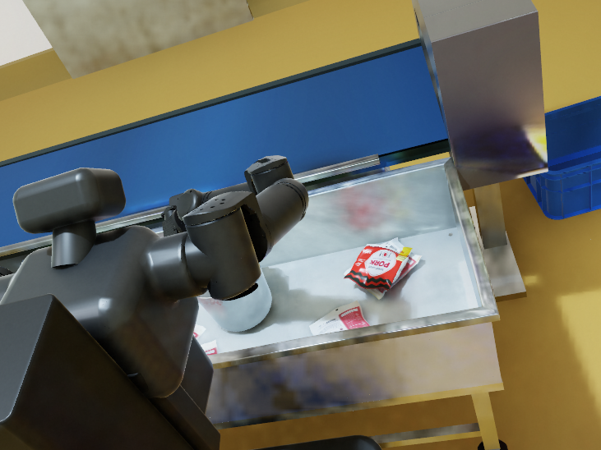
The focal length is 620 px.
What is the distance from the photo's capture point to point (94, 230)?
37.72 inches

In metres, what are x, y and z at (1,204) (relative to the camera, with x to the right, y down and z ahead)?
(-1.014, -0.071, 2.046)

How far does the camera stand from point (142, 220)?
1.734 meters

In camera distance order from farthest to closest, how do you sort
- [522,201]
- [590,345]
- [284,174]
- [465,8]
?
[522,201], [590,345], [465,8], [284,174]

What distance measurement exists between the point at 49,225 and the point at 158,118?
4.081ft

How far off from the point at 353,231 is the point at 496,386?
558mm

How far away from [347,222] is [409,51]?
0.594 metres

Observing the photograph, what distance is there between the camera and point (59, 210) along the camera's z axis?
2.957ft

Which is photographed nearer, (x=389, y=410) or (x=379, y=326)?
(x=379, y=326)

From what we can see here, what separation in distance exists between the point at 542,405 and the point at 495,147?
2.714ft

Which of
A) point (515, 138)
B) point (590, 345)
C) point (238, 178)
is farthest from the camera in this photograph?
point (590, 345)

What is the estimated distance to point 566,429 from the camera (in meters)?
1.797

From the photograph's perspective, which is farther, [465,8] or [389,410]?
[389,410]

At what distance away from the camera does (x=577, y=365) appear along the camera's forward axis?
1917 mm

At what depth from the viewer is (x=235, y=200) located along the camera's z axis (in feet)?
2.992

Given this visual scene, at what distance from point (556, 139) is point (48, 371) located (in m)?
2.240

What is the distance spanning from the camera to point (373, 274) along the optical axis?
1.641 metres

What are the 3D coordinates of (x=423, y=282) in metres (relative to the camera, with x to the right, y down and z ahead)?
(0.318, 0.151, 1.641)

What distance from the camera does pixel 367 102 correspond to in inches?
70.74

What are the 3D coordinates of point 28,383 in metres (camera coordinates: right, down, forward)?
(-0.304, 0.177, 0.676)

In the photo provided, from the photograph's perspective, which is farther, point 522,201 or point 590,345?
point 522,201

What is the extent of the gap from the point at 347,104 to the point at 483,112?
1.545ft

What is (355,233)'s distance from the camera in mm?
1754
